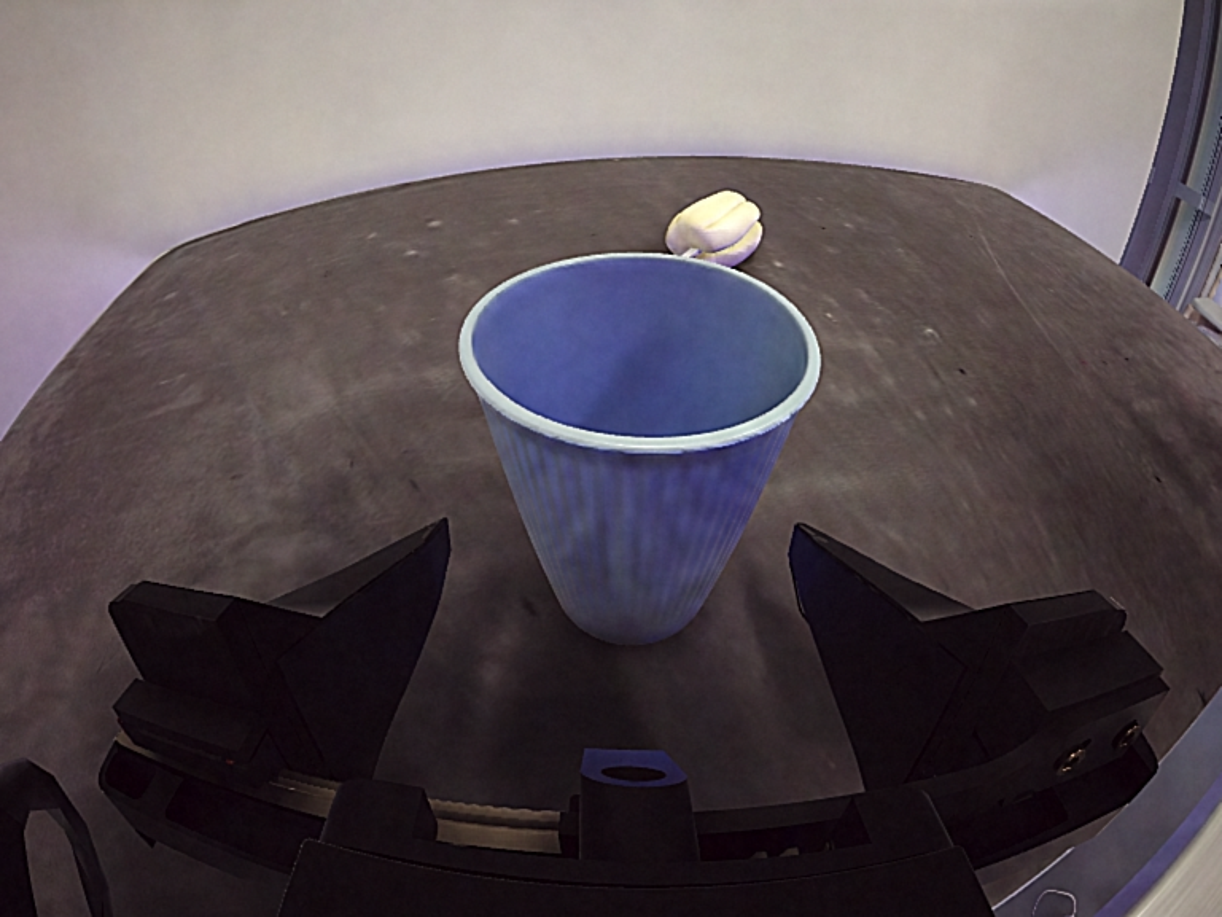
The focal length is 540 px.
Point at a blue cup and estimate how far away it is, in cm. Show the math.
Location: (702, 355)
Endpoints: (600, 254), (723, 568)
Size in pixels = sqrt((723 - 600)^2 + (568 - 254)^2) = 337 px
Actual size ≈ 9.5 cm
Distance from the camera = focal length * actual size / size in pixels = 540 * 9.5 / 337 = 15.2 cm
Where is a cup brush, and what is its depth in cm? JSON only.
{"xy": [700, 238], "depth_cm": 34.4}
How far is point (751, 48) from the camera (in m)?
0.56
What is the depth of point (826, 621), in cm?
11.2
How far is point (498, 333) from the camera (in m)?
0.14
